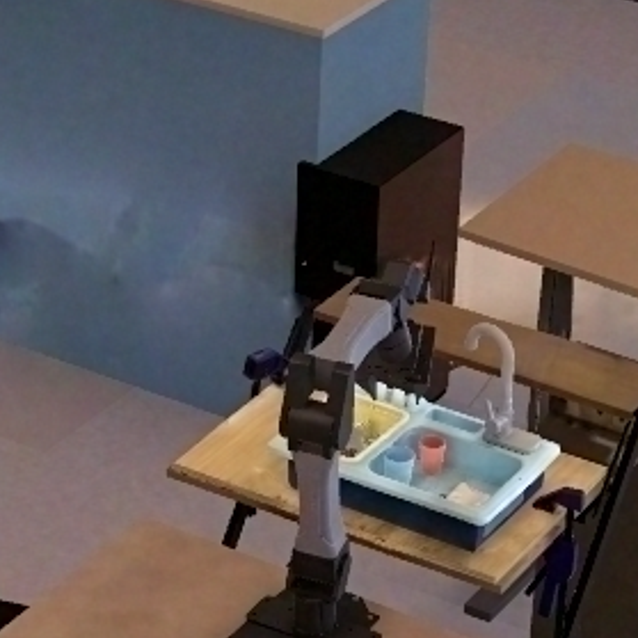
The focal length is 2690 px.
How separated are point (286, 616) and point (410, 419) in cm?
45.5

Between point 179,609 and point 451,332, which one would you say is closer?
point 179,609

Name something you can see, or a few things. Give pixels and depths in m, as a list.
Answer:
- light blue toy sink [481, 458]: 4.256 m

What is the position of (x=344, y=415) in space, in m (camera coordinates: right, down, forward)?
(0.035, 0.134, 3.760)

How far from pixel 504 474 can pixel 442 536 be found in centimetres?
17.3

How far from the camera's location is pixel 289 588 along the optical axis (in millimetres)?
3954

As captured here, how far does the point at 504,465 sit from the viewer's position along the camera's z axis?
4.24 m

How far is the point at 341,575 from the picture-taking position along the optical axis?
3.93 m

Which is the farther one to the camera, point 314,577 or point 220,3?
point 220,3

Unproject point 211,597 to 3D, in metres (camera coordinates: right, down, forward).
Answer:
(-0.163, 0.423, 4.071)

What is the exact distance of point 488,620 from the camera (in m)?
5.27

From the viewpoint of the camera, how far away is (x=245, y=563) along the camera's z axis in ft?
13.63

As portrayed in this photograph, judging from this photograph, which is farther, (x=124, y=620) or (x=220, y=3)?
(x=220, y=3)

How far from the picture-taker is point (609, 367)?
4492 mm

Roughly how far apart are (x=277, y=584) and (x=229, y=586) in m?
0.07

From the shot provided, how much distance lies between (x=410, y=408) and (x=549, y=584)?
35.8 centimetres

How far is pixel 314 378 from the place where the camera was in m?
3.80

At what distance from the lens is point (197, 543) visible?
4.20m
